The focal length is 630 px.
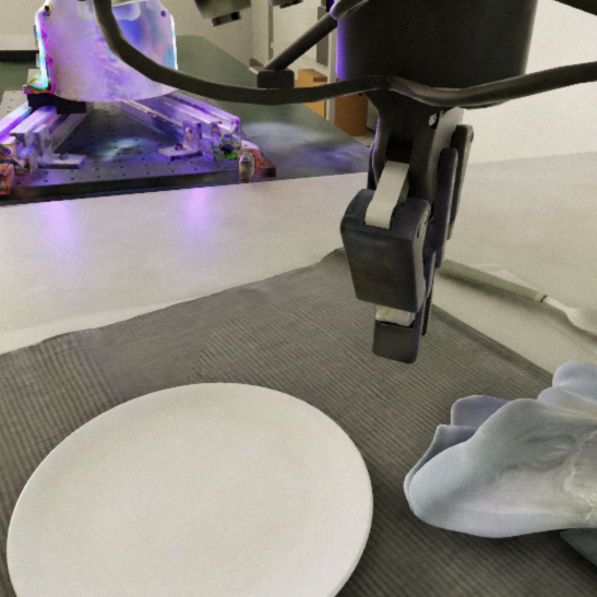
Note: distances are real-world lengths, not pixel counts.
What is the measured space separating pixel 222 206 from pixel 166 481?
342mm

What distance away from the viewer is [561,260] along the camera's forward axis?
0.50m

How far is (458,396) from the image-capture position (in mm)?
344

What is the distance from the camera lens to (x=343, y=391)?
0.35 m

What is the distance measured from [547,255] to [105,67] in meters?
0.50

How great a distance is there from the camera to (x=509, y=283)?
1.436 feet

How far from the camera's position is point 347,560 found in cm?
23.9

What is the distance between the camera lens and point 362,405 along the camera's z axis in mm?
337

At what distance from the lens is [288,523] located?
261 mm

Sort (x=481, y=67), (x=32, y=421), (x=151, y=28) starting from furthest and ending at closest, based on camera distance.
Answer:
1. (x=151, y=28)
2. (x=32, y=421)
3. (x=481, y=67)

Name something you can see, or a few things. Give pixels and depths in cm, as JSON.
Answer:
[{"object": "white plate", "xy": [172, 561], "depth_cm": 24.6}]

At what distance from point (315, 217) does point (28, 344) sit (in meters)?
0.27

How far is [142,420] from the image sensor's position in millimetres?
309

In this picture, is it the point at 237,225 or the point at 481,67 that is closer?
the point at 481,67

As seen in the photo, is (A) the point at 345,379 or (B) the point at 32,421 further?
(A) the point at 345,379

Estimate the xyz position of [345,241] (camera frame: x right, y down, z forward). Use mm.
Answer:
(17, -21, 228)

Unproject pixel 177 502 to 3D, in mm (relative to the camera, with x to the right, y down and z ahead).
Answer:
(-49, 83, 269)

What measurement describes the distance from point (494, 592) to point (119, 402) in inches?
7.79
